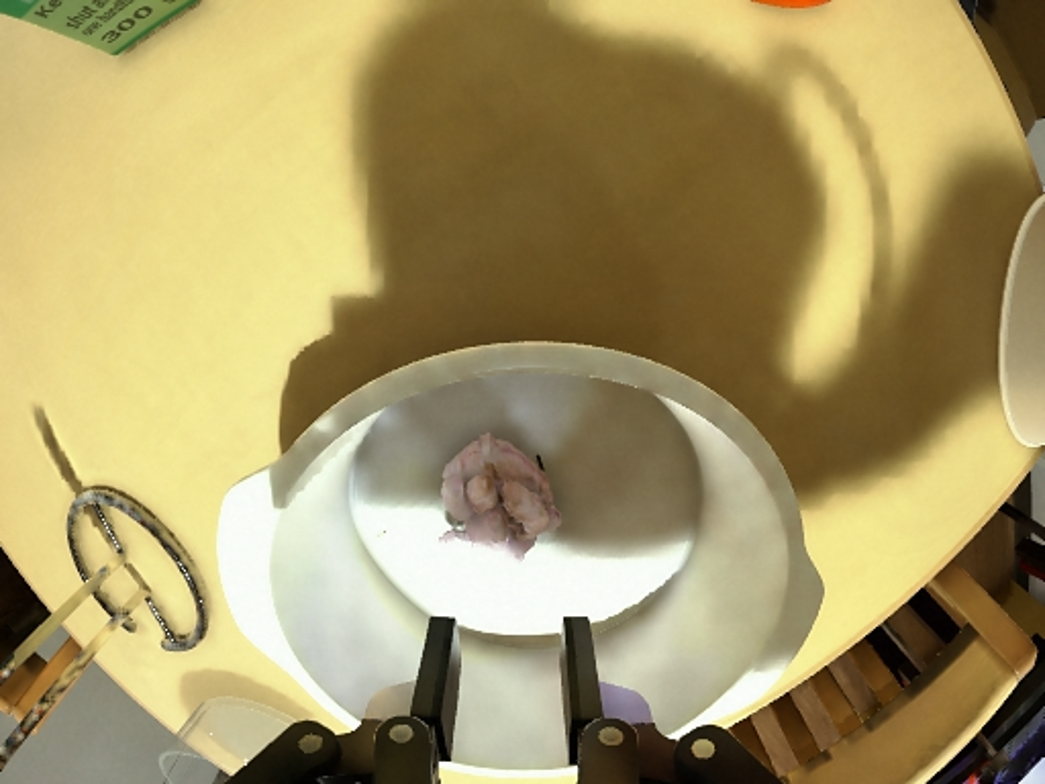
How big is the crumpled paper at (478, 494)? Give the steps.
True span ≈ 5.5 cm
Edge pixels: (447, 463), (532, 548)
Span in pixels = √((532 - 447)² + (548 - 463)²) = 120 px
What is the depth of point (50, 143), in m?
0.17
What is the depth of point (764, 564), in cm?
17.2
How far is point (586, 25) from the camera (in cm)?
17.7
